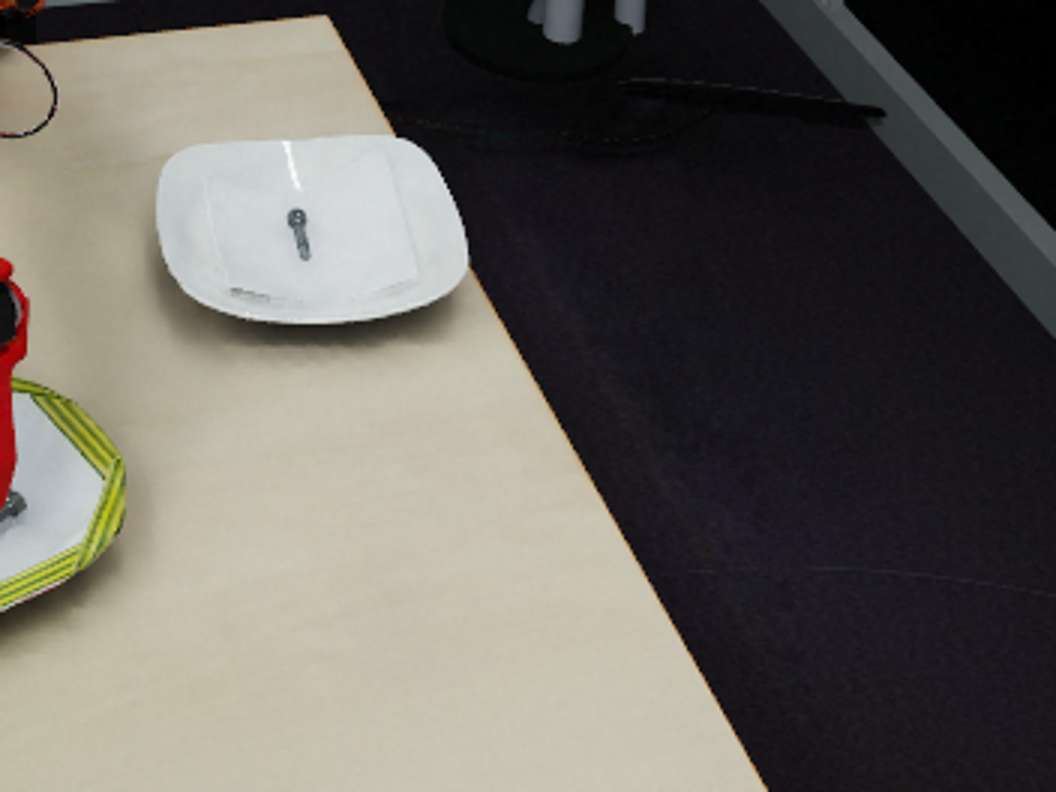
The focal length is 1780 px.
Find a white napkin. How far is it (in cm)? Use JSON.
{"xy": [379, 247], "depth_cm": 89.4}
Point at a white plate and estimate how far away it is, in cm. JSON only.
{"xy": [181, 244], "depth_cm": 85.8}
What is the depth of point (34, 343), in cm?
82.8
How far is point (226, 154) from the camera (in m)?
0.911
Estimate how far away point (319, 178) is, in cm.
92.3
